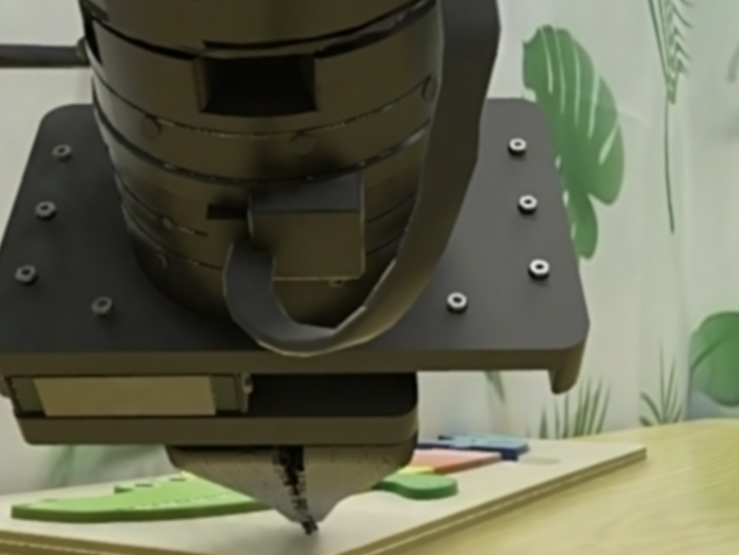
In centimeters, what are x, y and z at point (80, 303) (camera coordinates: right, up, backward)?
(-4.9, -0.4, -17.8)

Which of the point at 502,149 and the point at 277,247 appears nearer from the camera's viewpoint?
the point at 277,247

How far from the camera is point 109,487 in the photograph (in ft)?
1.095

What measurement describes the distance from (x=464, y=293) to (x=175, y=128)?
60 mm

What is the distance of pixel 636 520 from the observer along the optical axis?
32.5cm

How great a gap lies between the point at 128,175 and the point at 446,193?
7.6 centimetres

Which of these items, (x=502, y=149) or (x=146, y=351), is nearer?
(x=146, y=351)

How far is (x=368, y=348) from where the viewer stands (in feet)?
0.564

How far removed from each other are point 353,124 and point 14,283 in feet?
0.237

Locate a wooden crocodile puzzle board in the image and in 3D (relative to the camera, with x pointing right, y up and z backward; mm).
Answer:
(168, 544), at (-45, -59, -240)

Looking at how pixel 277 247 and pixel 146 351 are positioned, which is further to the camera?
pixel 146 351

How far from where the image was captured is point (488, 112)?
0.696 ft

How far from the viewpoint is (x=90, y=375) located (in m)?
0.176

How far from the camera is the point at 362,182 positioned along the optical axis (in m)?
0.151

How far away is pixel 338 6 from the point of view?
13.0 cm

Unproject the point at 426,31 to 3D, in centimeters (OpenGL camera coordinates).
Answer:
(0.8, 3.4, -14.5)

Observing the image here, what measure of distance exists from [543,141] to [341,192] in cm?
7.1

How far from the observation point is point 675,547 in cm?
28.1
